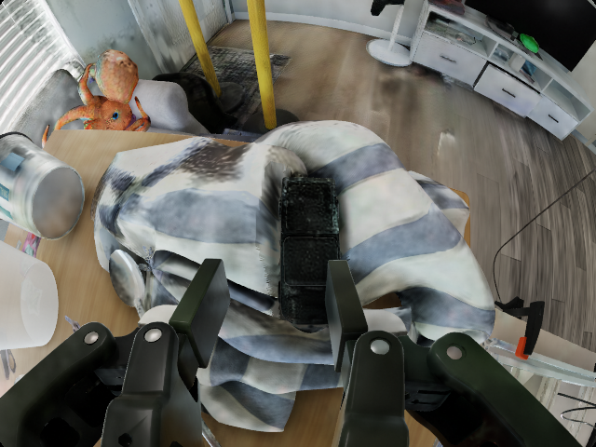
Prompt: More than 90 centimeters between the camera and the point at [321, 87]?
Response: Yes

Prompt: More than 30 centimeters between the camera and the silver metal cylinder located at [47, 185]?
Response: No

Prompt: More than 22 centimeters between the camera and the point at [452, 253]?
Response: No

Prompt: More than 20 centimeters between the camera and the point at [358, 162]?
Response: No

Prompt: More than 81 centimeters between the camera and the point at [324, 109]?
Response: Yes

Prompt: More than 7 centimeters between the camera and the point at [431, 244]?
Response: Yes

